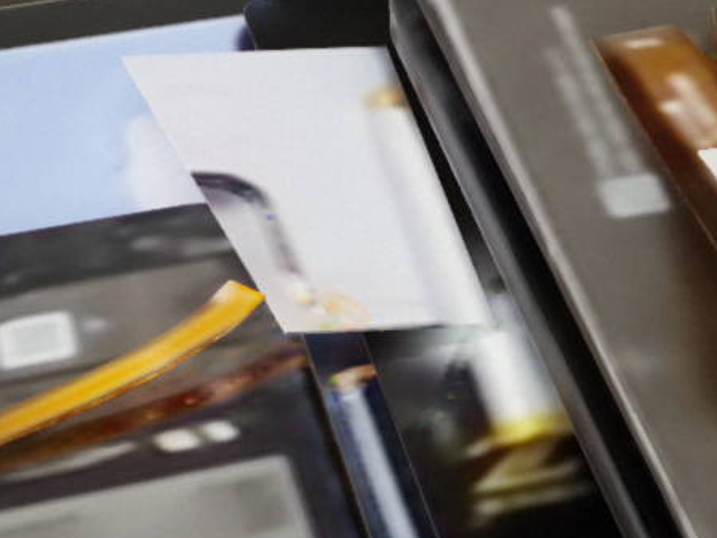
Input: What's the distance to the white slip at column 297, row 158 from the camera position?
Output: 333 mm
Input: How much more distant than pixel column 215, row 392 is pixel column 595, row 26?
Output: 51 mm
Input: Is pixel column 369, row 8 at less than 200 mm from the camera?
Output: No
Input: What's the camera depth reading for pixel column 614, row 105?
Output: 324 mm
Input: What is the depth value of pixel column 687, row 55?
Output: 324 mm
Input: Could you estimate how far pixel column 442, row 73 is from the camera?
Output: 342 mm
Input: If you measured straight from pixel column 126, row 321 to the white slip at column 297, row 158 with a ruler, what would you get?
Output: 43 mm
